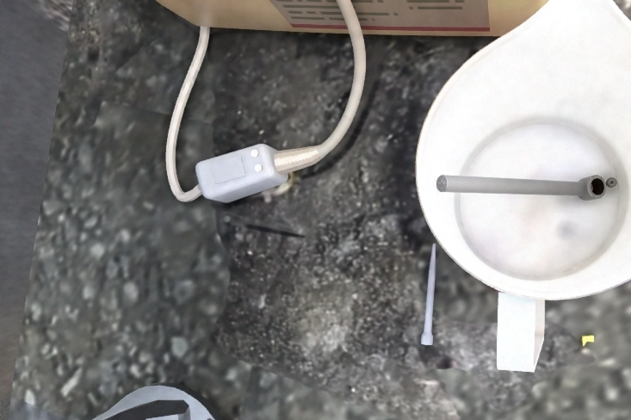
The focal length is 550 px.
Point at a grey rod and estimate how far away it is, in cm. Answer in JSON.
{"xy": [501, 185], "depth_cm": 34.1}
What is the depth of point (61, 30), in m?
0.592
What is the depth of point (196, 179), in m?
0.555
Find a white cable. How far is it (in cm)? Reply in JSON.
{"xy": [258, 161], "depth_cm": 48.4}
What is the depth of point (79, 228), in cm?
59.8
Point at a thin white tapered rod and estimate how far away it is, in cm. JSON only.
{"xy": [427, 337], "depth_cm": 47.8}
